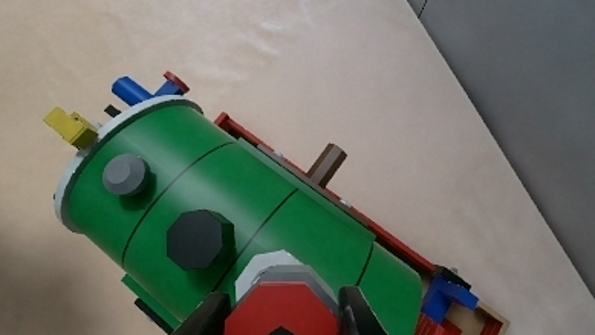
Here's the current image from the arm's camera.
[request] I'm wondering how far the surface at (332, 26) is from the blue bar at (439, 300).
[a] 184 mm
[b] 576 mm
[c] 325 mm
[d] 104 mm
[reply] c
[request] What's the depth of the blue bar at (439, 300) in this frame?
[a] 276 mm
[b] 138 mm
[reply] a
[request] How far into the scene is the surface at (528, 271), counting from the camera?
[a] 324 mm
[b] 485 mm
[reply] a
